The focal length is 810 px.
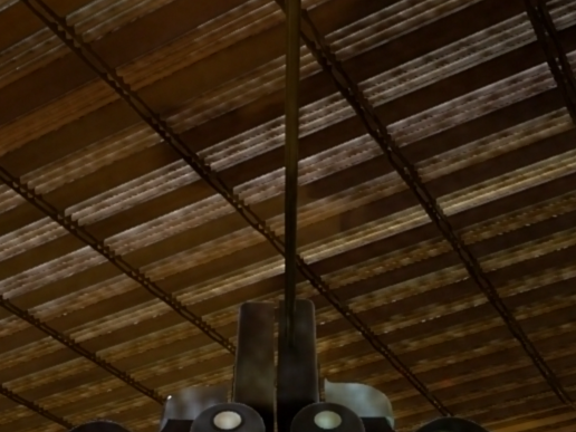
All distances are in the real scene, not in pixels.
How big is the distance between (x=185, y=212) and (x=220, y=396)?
113 mm

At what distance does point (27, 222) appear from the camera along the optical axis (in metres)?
0.253

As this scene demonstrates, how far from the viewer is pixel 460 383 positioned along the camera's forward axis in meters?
0.353

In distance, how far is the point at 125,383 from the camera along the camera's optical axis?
343 mm

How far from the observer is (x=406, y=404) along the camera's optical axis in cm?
36.6

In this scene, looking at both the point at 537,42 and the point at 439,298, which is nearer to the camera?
the point at 537,42

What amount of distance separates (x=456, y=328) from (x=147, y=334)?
0.389 feet

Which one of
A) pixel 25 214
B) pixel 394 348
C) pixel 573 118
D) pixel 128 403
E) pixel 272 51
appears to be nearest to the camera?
pixel 272 51

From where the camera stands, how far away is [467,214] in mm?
258

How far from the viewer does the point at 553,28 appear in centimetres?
19.8

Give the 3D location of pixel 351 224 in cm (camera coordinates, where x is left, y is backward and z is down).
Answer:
(-2.0, -26.0, 0.3)

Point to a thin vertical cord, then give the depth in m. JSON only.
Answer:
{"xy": [290, 174], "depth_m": 0.118}

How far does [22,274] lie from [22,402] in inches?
3.98

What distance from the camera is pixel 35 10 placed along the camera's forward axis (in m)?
0.187

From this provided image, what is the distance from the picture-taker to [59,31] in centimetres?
19.3

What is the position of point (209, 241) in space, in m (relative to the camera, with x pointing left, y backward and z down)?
(0.026, -0.267, 0.008)

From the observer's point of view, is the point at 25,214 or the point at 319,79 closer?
the point at 319,79

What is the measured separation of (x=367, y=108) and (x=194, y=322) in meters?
0.125
